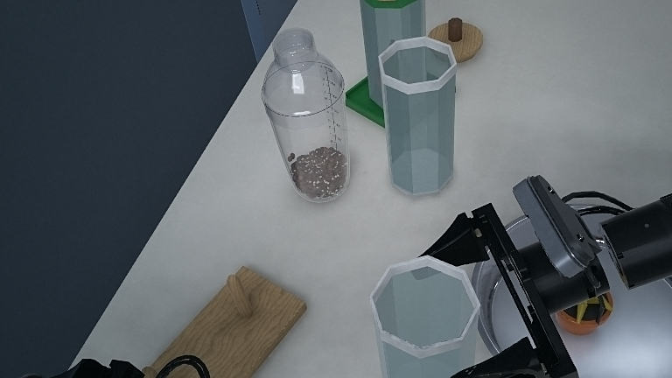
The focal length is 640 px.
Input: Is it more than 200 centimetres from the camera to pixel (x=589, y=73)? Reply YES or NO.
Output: NO
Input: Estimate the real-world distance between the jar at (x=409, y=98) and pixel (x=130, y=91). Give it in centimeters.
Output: 79.0
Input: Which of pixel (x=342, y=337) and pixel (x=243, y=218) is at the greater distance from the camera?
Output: pixel (x=243, y=218)
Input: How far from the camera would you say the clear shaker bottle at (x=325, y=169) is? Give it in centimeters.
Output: 74.7
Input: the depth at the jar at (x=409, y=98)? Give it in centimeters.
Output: 67.1
